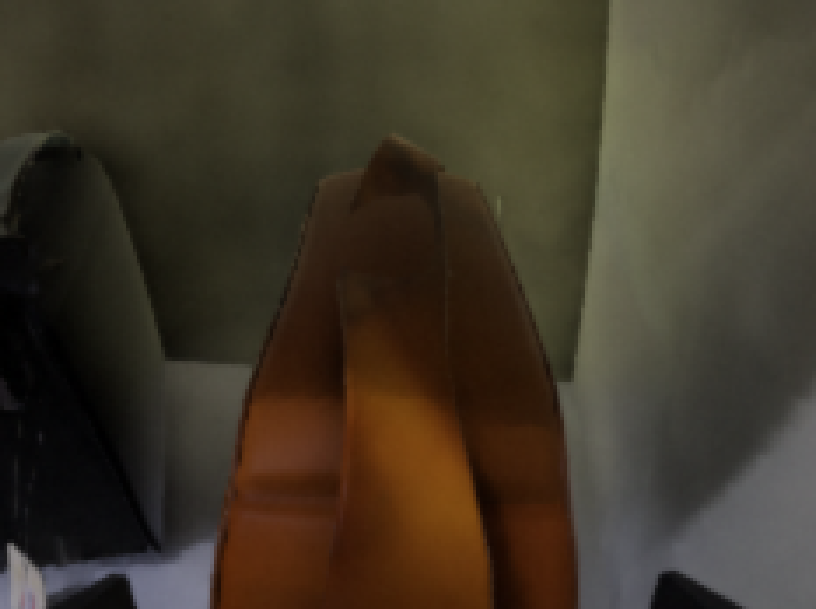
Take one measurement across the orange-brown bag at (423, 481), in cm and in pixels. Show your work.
Real size ≈ 7.2 cm
Edge pixels: (231, 464), (574, 495)
Size in pixels = √((574 − 231)² + (495 − 464)²) = 344 px
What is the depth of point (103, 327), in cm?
30.1
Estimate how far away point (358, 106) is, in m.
0.388
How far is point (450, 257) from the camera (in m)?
0.194
